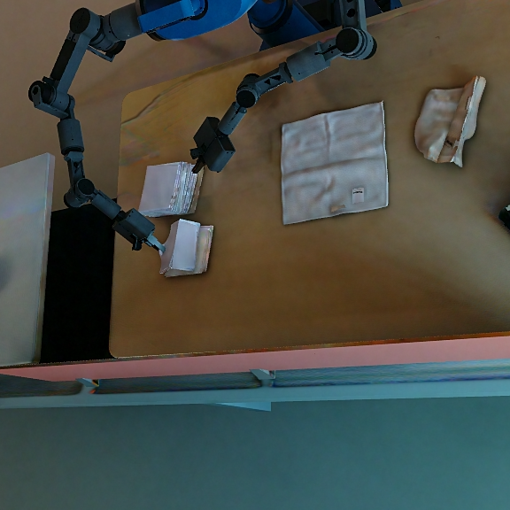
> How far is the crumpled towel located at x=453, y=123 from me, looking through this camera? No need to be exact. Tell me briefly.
Somewhere near 6 feet.
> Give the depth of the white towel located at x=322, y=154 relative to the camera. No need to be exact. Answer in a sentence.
The depth is 7 feet.
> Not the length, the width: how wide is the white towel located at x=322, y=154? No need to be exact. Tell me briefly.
About 1 foot across.
